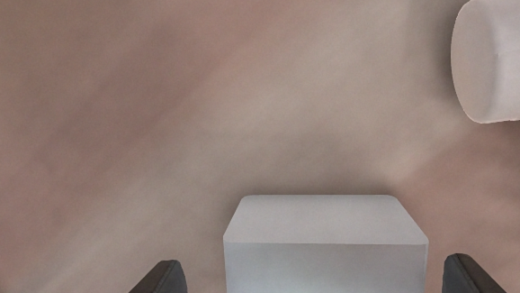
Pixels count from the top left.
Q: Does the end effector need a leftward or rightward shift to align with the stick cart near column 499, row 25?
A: right
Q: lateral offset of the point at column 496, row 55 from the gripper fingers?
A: right by 0.039 metres
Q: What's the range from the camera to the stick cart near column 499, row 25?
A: 0.083 metres
